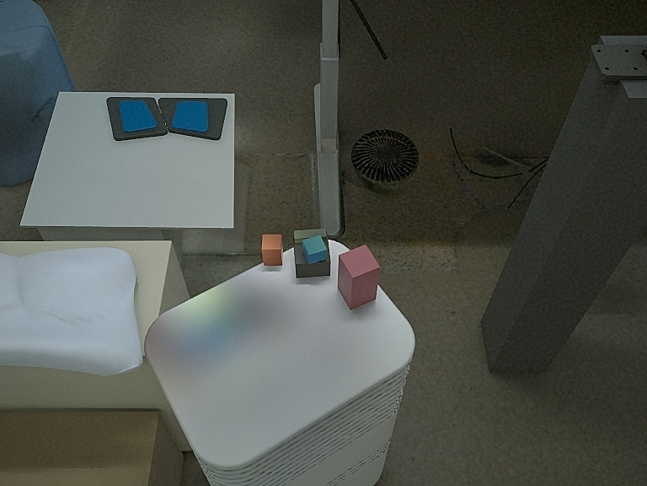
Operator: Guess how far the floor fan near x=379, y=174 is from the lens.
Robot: 1.8 metres
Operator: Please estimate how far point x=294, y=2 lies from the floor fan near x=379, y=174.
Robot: 1.0 metres
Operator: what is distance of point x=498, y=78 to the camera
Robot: 2.2 metres
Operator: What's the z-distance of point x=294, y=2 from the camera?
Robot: 2.5 metres
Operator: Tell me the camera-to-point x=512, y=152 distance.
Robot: 2.0 metres
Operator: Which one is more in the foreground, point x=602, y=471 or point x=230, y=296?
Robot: point x=230, y=296
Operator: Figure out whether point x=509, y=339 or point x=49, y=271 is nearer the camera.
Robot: point x=49, y=271
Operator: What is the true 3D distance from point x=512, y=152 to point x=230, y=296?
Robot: 1.3 metres
